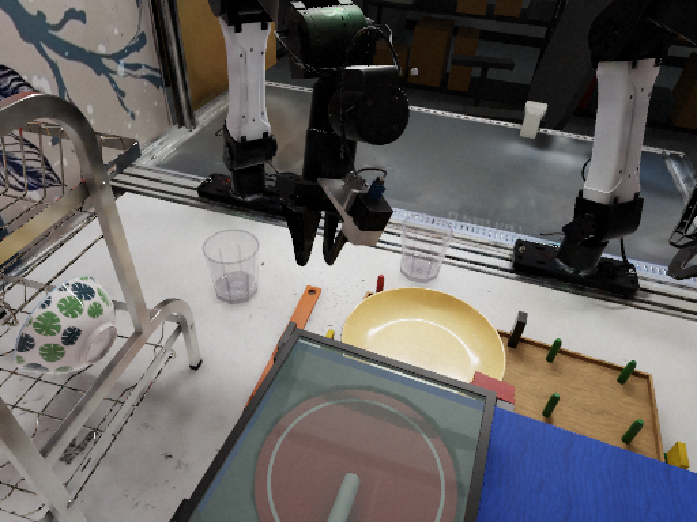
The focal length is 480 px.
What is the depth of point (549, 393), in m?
0.613
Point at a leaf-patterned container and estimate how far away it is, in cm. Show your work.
Location: (56, 335)
Edges: (37, 304), (95, 362)
Span in pixels = sqrt((95 - 37)^2 + (362 - 304)^2) = 82 px
Actual span: about 9.5 cm
Distance = focal length * actual span / span in pixels = 480 * 9.5 / 82 = 55.6 cm
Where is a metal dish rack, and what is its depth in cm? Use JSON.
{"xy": [75, 131], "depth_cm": 34.6}
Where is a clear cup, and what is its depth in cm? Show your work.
Location: (415, 260)
Edges: (419, 282), (429, 215)
Span in pixels = sqrt((429 - 419)^2 + (282 - 215)^2) = 68 px
Actual span: about 11.4 cm
Distance = focal length * actual span / span in pixels = 480 * 11.4 / 68 = 80.5 cm
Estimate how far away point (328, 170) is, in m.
0.526
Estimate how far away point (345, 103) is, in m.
0.460
